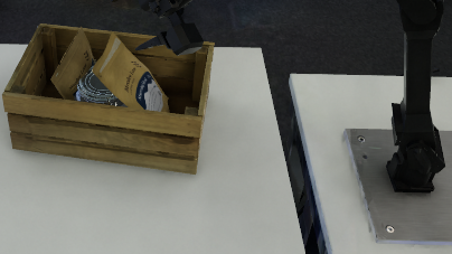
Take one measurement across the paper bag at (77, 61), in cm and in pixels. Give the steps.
Physical span ≈ 11.6 cm
Edges: (59, 93), (89, 42)
Span in pixels = √((89 - 59)² + (93 - 42)²) = 59 px
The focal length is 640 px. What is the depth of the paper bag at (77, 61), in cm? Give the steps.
Distance = focal length × physical span / span in pixels = 640 × 11.6 / 59 = 125.8 cm
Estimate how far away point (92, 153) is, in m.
1.183
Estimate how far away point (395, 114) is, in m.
1.040
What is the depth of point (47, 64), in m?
1.319
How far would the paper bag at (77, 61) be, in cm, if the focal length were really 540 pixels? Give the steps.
Distance = focal length × physical span / span in pixels = 540 × 11.6 / 59 = 106.2 cm
